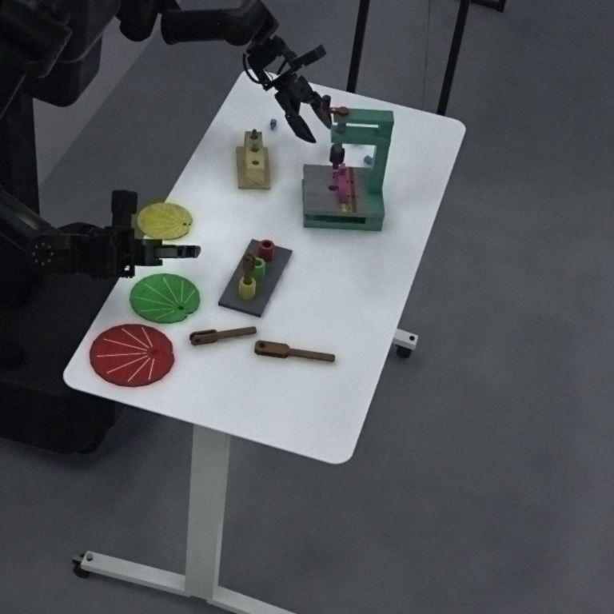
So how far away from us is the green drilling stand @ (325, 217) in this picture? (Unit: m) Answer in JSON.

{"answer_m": 3.05}

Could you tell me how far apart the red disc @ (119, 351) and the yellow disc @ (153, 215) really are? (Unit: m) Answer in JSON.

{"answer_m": 0.43}

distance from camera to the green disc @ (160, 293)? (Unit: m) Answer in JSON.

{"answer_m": 2.83}

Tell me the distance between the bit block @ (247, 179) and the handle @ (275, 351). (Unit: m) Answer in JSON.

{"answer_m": 0.54}

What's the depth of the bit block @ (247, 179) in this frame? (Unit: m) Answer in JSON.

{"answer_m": 3.09}

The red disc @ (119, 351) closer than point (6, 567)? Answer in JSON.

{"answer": true}

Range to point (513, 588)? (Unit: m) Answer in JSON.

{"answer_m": 3.33}

